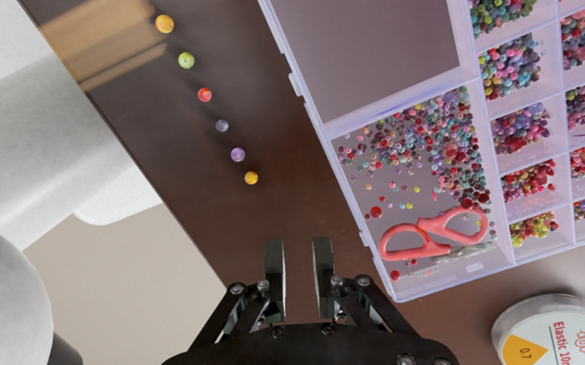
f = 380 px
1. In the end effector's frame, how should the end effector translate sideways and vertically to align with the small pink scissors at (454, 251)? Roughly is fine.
0.09 meters right and 0.03 meters down
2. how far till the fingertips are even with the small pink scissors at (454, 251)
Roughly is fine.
approx. 0.03 meters
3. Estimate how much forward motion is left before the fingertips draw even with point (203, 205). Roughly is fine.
approx. 0.04 meters
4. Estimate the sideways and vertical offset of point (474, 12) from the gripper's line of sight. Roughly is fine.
0.07 meters right and 0.10 meters up
